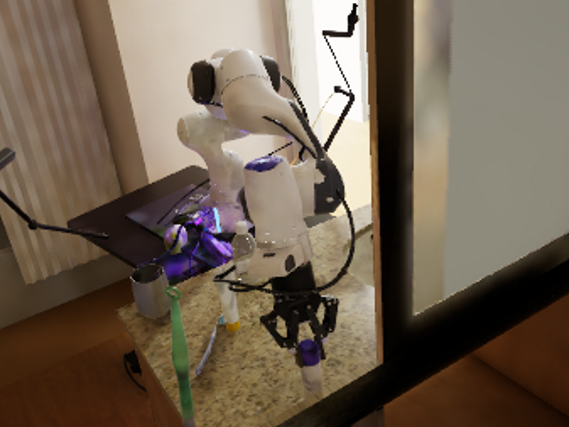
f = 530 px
Prompt: Depth estimate for the long pole seen at (179, 370), please. No need to be exact. Write numbers in words.
Response: seventy-four centimetres

Prompt: The surface at (382, 91) from the long pole seen at (179, 370), distance? No need to be exact. Write numbers in words.
Response: forty-seven centimetres

Prompt: In this picture, how far from the camera is the surface at (429, 108)? No need to be exact. Write numbers in words.
Response: eighty centimetres

Prompt: How far away from the viewer does the surface at (419, 306) sit? No need to be exact. Write numbers in words.
Response: ninety-five centimetres

Prompt: If you measured straight from the surface at (108, 36) to the silver container seen at (146, 291) with a ruler, what would you get? No need to be exact. Write numbers in words.
Response: one hundred thirty-six centimetres

Prompt: Estimate how far the surface at (203, 289) lies from the surface at (532, 390) in the physical scene. No need to be exact. Write numbers in words.
Response: one hundred twenty-two centimetres

